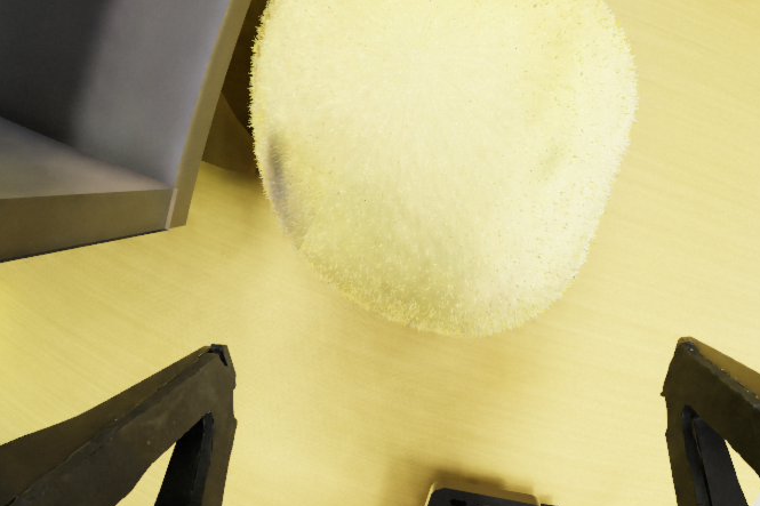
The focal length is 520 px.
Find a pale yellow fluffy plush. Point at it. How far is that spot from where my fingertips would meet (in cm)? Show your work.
Where the fingertips would meet: at (447, 377), depth: about 9.5 cm
Pale yellow fluffy plush: at (496, 152), depth: about 17.6 cm
Forward = object depth - fingertip depth = 17.6 - 9.5 = 8.1 cm
Right of the fingertips: about 1.8 cm
Down from the fingertips: about -4.8 cm
Total distance = sqrt(forward^2 + right^2 + down^2) = sqrt(8.1^2 + 1.8^2 + (-4.8)^2) = 9.6 cm
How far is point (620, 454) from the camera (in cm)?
29.3
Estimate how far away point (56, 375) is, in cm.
31.4
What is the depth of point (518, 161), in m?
0.178
